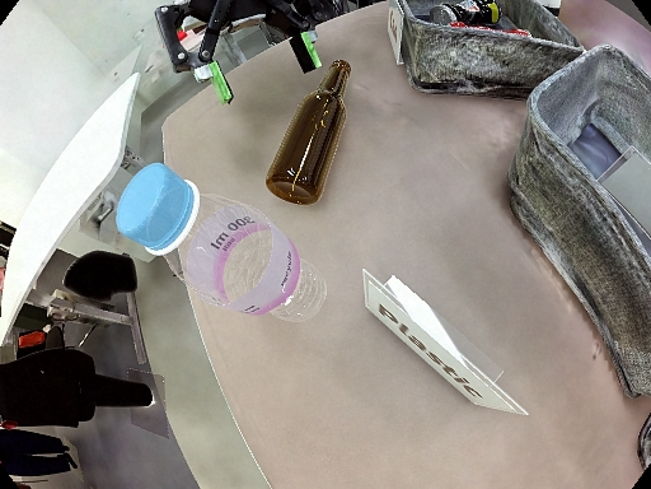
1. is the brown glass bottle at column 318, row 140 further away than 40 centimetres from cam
No.
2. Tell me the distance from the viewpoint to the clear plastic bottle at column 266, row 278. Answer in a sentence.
Its depth is about 12.1 centimetres.
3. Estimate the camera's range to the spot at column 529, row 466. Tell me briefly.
Close to 12.1 centimetres.
